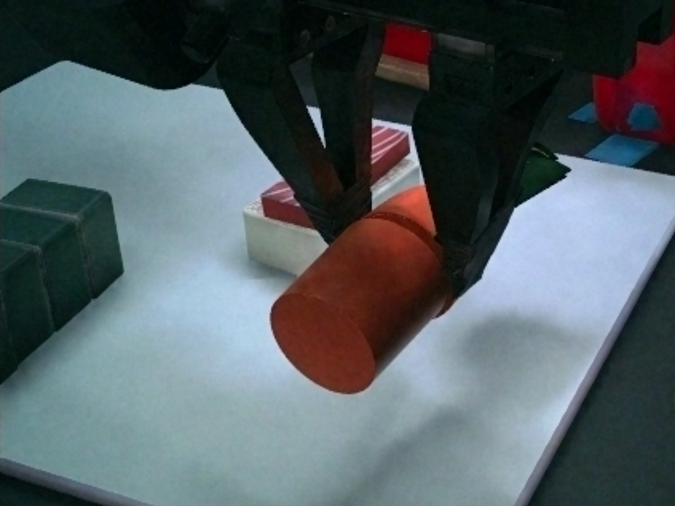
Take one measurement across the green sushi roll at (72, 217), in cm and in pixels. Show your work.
True span ≈ 4.8 cm
Opposite edges: (34, 179), (124, 270)
Apparent span = √((124 − 34)² + (270 − 179)²) = 128 px
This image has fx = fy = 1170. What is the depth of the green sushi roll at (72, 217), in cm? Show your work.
Distance from the camera = focal length × true span ÷ apparent span = 1170 × 4.8 ÷ 128 = 43.9 cm
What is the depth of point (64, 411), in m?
0.393
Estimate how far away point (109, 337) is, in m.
0.429
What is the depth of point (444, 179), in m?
0.311
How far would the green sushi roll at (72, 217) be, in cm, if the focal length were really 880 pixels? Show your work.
Distance from the camera = focal length × true span ÷ apparent span = 880 × 4.8 ÷ 128 = 33.0 cm
